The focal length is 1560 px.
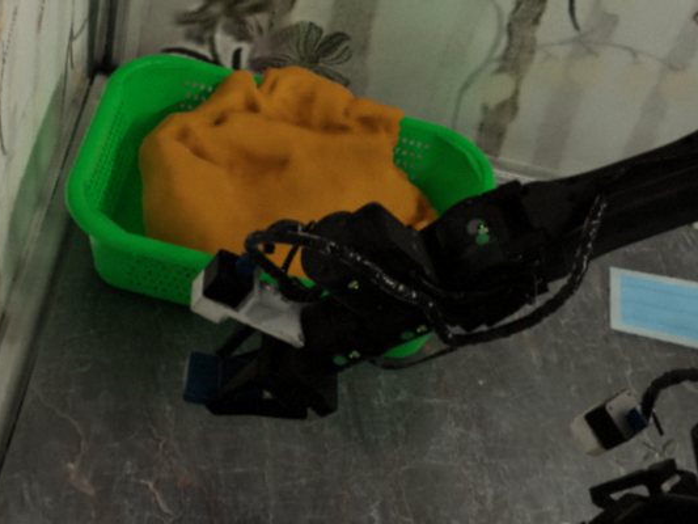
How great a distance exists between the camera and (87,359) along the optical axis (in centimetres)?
136.8

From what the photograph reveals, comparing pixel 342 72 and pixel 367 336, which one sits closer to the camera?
pixel 367 336

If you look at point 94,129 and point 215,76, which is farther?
point 215,76

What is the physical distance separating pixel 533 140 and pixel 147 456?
629 millimetres

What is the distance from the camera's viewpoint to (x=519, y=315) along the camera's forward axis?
4.986 feet

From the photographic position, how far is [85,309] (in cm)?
140.6

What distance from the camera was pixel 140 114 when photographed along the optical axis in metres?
1.52

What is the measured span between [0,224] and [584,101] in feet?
2.17

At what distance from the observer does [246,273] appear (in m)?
1.16

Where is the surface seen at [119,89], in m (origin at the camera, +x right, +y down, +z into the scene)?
(-0.215, -0.162, 1.467)

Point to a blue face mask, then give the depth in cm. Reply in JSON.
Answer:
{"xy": [676, 312], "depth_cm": 156.5}

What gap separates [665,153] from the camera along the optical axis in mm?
1167

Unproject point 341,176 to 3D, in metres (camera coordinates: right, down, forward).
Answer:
(-0.008, -0.083, 1.505)

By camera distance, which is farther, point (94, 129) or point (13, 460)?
point (94, 129)

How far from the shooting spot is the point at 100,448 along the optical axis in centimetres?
130.7

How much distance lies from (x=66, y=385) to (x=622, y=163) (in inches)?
20.25

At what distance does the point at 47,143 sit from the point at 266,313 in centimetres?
43.0

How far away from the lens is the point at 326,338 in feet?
3.91
